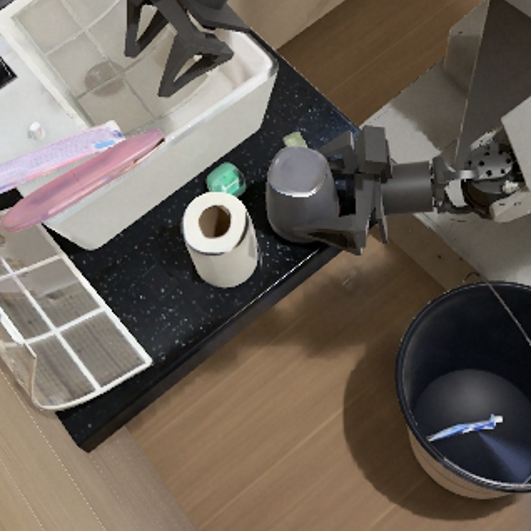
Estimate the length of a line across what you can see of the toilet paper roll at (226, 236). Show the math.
Real size ≈ 7.4 cm
Edges: (190, 252), (253, 225)
Size in the image = sqrt((253 - 190)^2 + (252 - 225)^2) = 69 px
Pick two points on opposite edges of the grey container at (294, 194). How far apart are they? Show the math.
Real size ≈ 8.1 cm
Edges: (267, 194), (337, 194)
Size in the image = 337 - 267 = 70 px
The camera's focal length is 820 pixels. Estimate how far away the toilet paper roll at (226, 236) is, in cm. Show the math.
Distance = focal length * real size / size in the image = 820 * 7.4 / 69 = 87.9 cm
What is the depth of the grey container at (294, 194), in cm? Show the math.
Distance = focal length * real size / size in the image = 820 * 8.1 / 70 = 94.9 cm
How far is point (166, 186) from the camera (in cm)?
98.8
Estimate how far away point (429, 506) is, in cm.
155.6
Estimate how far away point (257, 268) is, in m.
0.958
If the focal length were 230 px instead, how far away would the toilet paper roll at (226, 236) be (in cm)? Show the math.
Distance = focal length * real size / size in the image = 230 * 7.4 / 69 = 24.7 cm
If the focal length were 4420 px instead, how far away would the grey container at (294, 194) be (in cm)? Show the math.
Distance = focal length * real size / size in the image = 4420 * 8.1 / 70 = 511.5 cm
